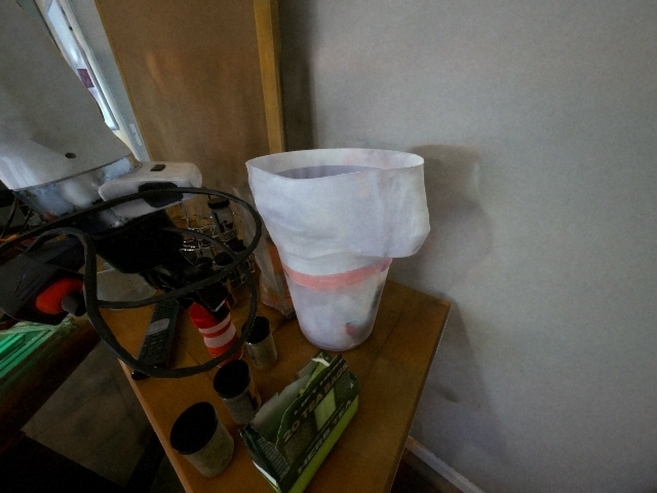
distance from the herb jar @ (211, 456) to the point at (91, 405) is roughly 156 centimeters
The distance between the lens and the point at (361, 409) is 32 centimeters.
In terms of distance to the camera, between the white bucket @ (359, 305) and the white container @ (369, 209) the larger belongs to the white bucket.
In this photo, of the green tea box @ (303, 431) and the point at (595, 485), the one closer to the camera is the green tea box @ (303, 431).
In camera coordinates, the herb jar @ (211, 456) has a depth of 25 centimeters.
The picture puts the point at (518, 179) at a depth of 36 centimeters.
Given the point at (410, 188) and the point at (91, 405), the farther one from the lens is the point at (91, 405).
